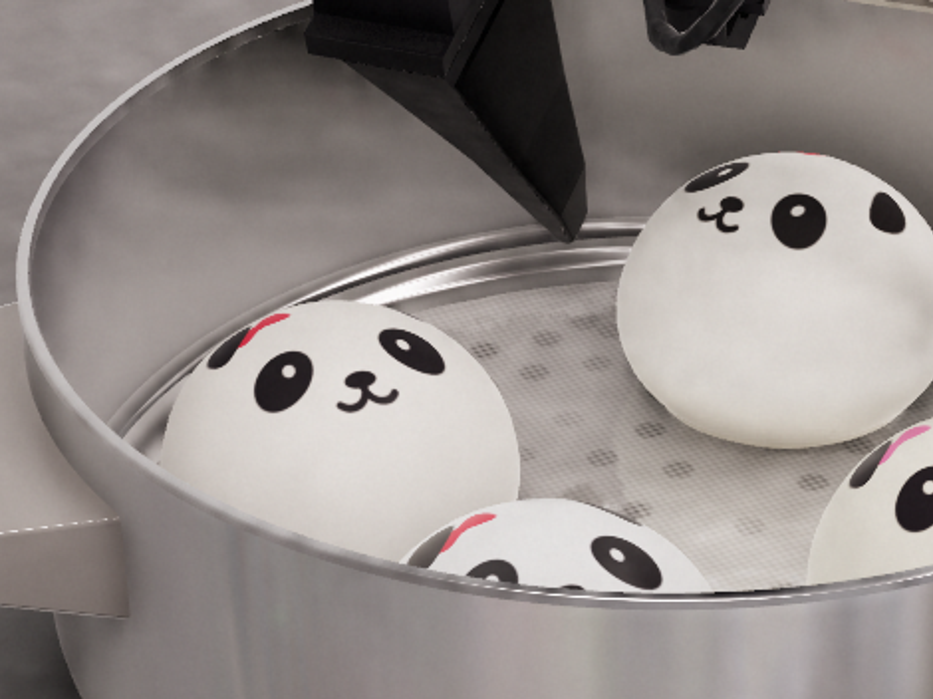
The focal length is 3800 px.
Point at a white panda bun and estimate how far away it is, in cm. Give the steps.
Position in the image: (745, 308)
Edges: (786, 153), (786, 448)
Size in the image = 448 - 153 = 295 px
True size: about 6.1 cm
Depth = focal length * true size / size in the image = 3800 * 6.1 / 295 = 78.6 cm
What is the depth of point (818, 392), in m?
0.76
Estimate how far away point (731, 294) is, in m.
0.76
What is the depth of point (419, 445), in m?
0.71
